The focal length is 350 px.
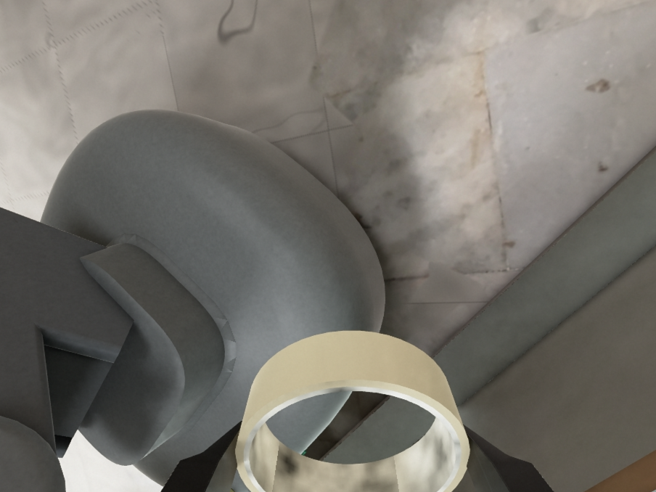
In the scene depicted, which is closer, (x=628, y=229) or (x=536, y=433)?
(x=536, y=433)

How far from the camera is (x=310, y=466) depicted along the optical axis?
16.4 cm

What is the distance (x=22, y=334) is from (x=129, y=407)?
0.520ft

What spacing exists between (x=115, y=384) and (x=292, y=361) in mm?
403

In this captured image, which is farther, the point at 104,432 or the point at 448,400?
the point at 104,432

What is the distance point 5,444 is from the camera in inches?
9.12

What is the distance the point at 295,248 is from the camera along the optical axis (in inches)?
16.14

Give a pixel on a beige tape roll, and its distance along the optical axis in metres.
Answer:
[262,458], 0.146 metres

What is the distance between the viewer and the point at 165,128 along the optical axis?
45.4cm

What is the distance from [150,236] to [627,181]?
2.083 ft

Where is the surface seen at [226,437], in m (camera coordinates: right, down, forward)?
(-0.036, 0.068, 0.129)

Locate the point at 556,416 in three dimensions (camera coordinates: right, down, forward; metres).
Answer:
(0.257, 0.191, 0.399)

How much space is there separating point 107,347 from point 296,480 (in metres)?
0.285

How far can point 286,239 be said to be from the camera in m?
0.411

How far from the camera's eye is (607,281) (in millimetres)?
501

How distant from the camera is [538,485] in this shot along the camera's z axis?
100 mm

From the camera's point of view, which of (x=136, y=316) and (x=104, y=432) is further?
(x=104, y=432)

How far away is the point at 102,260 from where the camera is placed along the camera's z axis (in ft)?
1.358
